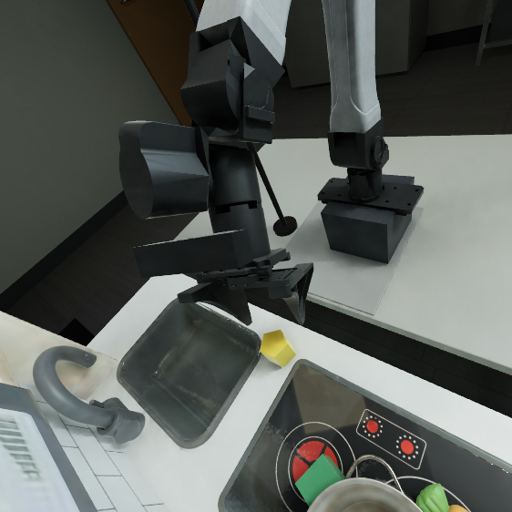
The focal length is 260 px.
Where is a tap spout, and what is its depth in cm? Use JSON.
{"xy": [58, 397], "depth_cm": 30.0}
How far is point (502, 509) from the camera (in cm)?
22.7
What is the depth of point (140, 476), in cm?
33.6
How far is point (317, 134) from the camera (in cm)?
193.4
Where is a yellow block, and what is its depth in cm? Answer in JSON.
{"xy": [270, 348], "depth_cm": 34.7}
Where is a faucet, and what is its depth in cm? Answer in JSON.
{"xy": [130, 421], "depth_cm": 35.4}
